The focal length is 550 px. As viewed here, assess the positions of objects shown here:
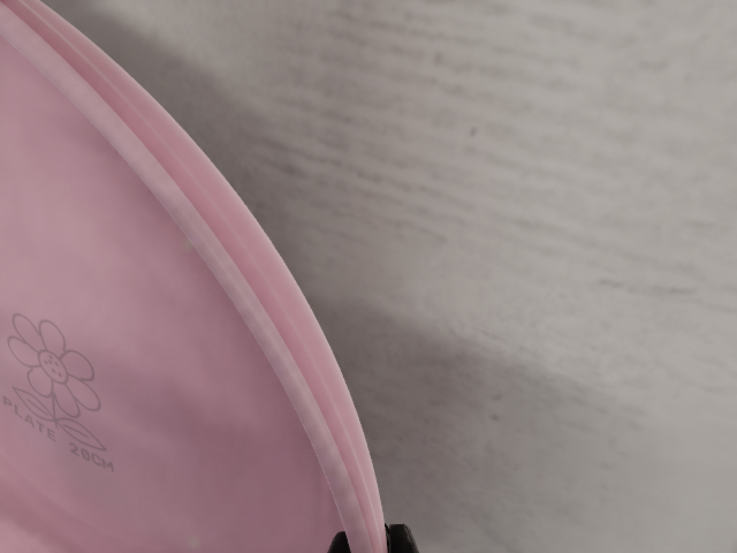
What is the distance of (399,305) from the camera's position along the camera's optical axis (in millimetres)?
125

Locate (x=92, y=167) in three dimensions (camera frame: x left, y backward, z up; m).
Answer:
(0.049, -0.097, 0.019)

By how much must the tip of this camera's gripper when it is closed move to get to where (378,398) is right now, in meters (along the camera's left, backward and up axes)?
(-0.002, -0.046, 0.016)

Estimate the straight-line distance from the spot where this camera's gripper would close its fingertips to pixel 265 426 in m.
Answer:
0.03

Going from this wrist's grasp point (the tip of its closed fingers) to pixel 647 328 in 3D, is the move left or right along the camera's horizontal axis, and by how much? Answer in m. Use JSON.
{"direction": "right", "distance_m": 0.053}

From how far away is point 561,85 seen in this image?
94mm

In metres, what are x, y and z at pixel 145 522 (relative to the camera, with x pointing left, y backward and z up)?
(0.060, -0.148, -0.066)

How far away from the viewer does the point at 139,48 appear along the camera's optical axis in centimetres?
12.3

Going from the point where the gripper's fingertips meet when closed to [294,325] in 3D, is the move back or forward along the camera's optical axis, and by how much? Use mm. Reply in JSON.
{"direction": "back", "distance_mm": 28}

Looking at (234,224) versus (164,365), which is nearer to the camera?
(234,224)

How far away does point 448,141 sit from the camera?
10.5cm

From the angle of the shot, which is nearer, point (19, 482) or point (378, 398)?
point (378, 398)

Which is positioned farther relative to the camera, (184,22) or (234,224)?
(184,22)

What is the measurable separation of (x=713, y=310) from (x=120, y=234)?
0.360ft

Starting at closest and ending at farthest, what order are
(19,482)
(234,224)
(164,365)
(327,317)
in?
(234,224), (164,365), (327,317), (19,482)

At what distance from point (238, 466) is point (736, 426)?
10.1 centimetres

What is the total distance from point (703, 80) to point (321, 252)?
0.261ft

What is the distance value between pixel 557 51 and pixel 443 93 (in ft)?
0.07

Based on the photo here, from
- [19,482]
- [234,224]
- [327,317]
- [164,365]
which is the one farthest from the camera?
[19,482]

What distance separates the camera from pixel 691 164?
0.09m

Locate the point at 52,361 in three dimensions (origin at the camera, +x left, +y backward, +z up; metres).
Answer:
(0.077, -0.133, -0.021)

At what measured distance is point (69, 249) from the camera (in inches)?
4.39

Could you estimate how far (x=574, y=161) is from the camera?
98mm

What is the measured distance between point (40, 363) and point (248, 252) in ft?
0.33

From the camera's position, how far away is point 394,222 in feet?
0.38

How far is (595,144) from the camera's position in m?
0.10

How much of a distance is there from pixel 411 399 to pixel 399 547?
0.05m
